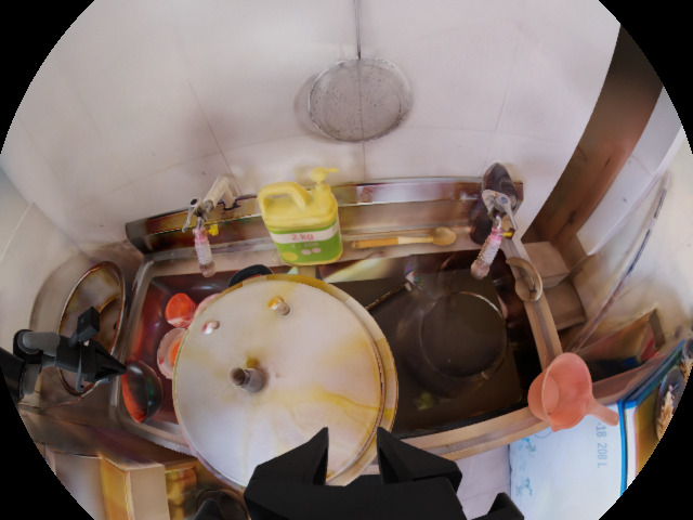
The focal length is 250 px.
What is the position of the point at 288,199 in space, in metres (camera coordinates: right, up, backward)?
(-0.113, 0.117, -0.469)

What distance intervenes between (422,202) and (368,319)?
1.205ft

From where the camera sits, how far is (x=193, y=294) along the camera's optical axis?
724mm

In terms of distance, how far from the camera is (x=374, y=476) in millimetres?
720

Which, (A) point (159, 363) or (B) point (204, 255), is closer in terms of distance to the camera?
(B) point (204, 255)

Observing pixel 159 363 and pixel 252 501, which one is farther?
pixel 159 363

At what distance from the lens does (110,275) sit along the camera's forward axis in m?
0.636

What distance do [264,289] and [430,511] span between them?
30.7 centimetres

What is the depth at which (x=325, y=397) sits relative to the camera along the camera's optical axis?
0.236 metres

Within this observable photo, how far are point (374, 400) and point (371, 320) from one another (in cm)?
10.1

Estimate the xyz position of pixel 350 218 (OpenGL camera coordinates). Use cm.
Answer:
(0.9, 10.1, -60.2)

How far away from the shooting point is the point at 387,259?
1.990 ft

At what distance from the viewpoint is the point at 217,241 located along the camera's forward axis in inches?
25.25

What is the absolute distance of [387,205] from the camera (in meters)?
0.569

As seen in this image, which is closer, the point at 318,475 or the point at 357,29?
the point at 318,475

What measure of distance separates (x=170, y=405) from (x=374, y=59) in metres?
1.071

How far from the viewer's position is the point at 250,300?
0.308 meters
